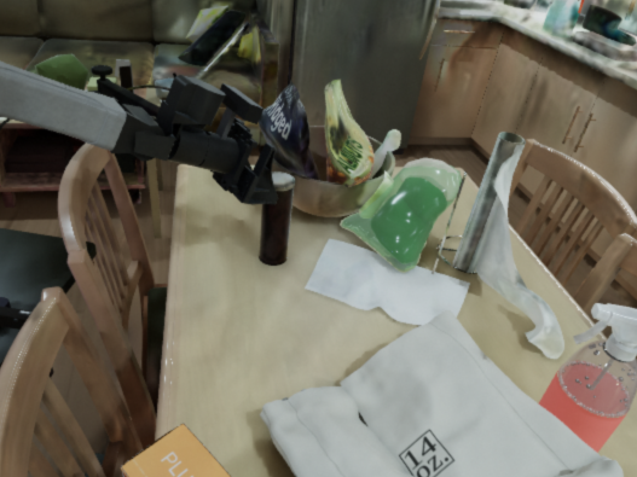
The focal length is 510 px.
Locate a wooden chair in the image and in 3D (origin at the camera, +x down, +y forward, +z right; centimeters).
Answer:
(10, 416), at (18.9, 53.6, -32.8)

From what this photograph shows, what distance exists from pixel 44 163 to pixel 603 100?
2501 mm

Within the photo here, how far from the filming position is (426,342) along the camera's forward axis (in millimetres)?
722

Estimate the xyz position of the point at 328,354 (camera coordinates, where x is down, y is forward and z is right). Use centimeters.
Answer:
(18.0, 79.0, 1.5)

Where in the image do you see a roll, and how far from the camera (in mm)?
(491, 262), 934 mm

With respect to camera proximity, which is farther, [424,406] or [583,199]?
[583,199]

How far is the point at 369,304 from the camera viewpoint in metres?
0.89

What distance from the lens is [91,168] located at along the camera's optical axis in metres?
1.01

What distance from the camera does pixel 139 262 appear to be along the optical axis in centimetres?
127.5

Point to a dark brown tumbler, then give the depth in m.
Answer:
(273, 232), 0.904 m

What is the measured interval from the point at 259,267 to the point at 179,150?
303 millimetres

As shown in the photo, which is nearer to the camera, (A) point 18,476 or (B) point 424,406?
(A) point 18,476

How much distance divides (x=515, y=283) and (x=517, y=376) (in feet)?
0.52

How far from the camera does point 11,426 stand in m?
0.53

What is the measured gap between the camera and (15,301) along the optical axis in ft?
2.46

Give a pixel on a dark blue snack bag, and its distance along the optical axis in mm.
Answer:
(287, 123), 925 mm

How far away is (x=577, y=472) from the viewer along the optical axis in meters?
0.55

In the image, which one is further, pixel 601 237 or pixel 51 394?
pixel 601 237

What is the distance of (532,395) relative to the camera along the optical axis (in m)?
0.77

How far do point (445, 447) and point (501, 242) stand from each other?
16.01 inches

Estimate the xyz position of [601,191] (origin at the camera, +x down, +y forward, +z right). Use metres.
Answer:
(-0.105, 1.137, 0.629)
